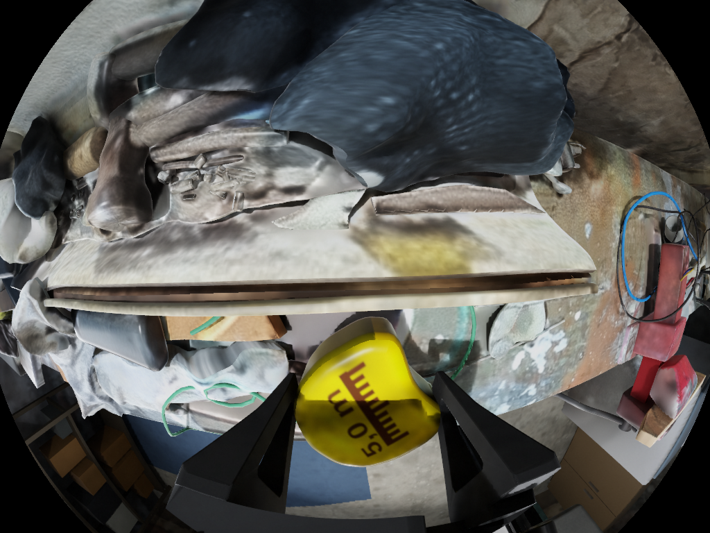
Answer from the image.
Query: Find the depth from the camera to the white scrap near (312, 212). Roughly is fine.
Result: around 12 centimeters
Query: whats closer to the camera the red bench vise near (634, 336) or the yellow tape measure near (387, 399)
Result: the yellow tape measure
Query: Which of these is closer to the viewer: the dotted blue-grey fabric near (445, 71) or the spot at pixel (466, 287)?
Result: the dotted blue-grey fabric near (445, 71)
